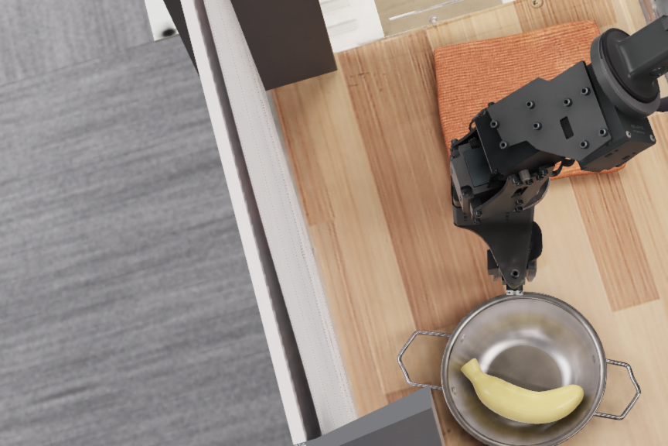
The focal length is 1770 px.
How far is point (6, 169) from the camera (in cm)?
185.5
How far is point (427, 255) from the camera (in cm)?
113.6
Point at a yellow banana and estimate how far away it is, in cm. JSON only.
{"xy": [506, 392], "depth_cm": 107.7}
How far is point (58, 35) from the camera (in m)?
1.894
